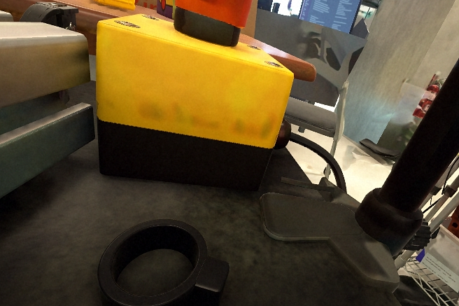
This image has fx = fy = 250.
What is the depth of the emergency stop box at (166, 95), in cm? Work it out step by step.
True size ≈ 7.1 cm
Edges: (95, 95), (289, 95)
Size in the image = 289 - 95 = 194 px
Depth = focal length × true size / size in the image = 250 × 7.1 / 194 = 9.1 cm
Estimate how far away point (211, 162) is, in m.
0.108
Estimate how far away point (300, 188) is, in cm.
13.6
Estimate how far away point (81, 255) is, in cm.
7.2
